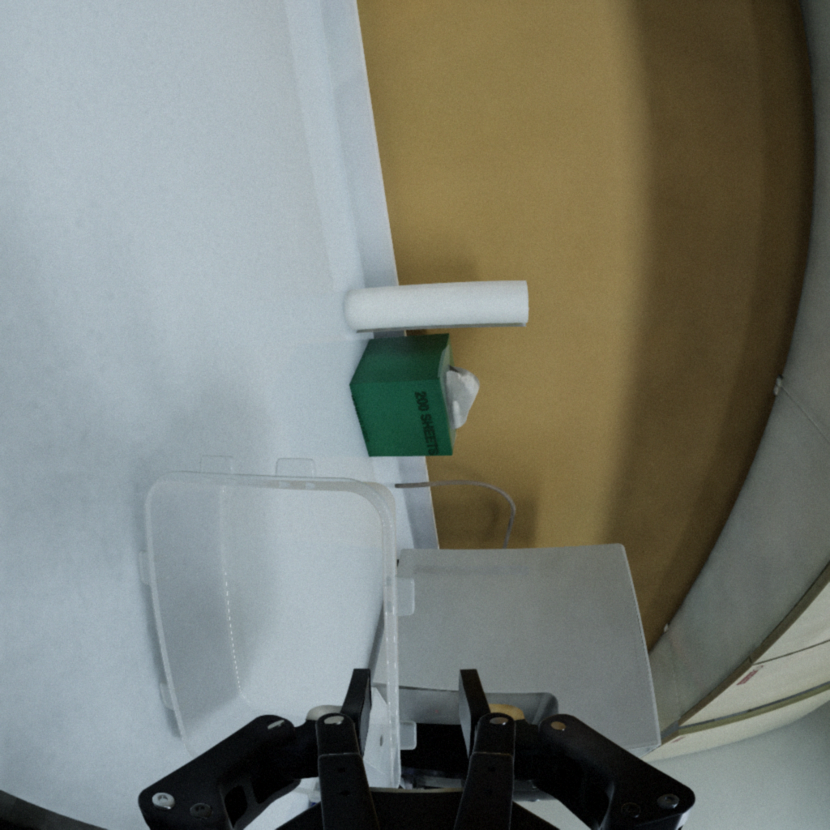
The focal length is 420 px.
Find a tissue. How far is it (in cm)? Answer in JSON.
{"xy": [467, 393], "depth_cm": 51.0}
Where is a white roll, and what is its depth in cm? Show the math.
Location: (488, 301)
Endpoints: (344, 310), (528, 302)
Span in pixels = √((528 − 344)² + (310 − 302)²) = 184 px
Physical span ≈ 21.2 cm
Distance = focal length × physical span ÷ span in pixels = 420 × 21.2 ÷ 184 = 48.4 cm
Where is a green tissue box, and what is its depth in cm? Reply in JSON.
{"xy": [386, 394], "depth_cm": 49.6}
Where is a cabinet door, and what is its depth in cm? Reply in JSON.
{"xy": [816, 659], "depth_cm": 50.3}
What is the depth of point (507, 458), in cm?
71.0
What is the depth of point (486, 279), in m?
0.55
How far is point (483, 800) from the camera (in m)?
0.07
